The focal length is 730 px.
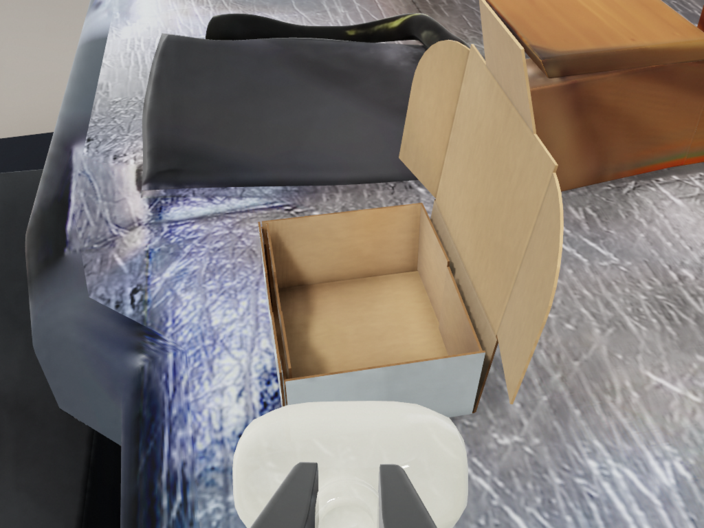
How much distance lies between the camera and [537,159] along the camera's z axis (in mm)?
172

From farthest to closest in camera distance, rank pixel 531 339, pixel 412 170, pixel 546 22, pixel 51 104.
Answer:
1. pixel 51 104
2. pixel 546 22
3. pixel 412 170
4. pixel 531 339

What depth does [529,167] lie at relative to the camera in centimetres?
17.7

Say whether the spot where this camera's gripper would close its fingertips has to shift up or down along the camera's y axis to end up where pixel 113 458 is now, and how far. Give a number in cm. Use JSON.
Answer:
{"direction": "down", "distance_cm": 7.8}

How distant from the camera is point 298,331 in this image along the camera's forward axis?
0.805 feet

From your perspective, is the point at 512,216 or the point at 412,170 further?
the point at 412,170

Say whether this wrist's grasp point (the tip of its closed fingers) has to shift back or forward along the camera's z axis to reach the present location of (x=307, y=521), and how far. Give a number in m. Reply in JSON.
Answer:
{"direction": "back", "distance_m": 0.021}

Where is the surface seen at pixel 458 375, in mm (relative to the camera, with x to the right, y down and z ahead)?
(30, 31, 205)

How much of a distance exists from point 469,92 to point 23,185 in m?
0.435

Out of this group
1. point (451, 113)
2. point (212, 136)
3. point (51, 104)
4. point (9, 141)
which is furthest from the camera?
point (51, 104)

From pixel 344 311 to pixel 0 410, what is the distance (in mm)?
241

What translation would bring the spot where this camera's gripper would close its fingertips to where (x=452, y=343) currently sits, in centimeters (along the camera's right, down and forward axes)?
(3.2, -0.9, 12.1)

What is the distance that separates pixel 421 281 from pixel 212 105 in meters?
0.148

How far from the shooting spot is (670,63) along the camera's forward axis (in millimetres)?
286

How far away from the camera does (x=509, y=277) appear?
0.623ft

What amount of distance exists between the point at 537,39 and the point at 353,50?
5.01 inches

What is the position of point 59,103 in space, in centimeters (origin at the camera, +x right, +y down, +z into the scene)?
(-45.2, -24.8, 112.3)

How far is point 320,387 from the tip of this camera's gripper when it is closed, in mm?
90

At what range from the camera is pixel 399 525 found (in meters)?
0.083

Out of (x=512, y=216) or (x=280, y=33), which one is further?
(x=280, y=33)

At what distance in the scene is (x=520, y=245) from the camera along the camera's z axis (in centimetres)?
18.3

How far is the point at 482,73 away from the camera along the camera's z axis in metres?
0.202

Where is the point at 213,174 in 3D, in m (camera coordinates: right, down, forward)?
(-0.058, -0.038, 0.305)

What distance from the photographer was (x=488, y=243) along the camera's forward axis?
20.3cm

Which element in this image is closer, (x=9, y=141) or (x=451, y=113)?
(x=451, y=113)

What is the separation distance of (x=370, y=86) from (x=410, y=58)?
0.122ft

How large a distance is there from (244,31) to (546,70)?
0.630 ft
